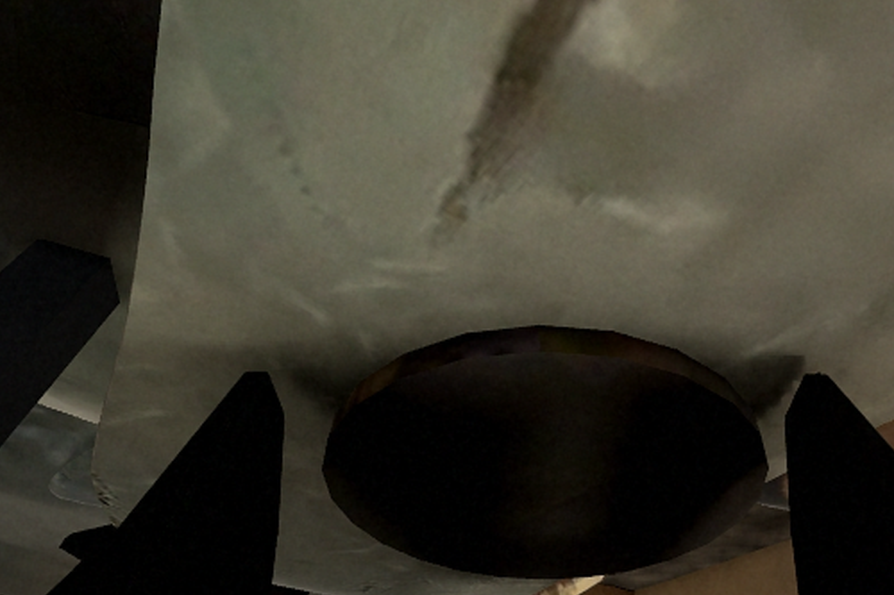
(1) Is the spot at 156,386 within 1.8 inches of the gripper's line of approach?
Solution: no
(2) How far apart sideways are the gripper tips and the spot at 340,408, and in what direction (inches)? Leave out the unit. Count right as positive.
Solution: -1.4
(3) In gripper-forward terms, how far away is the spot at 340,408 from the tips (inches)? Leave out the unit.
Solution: 0.2
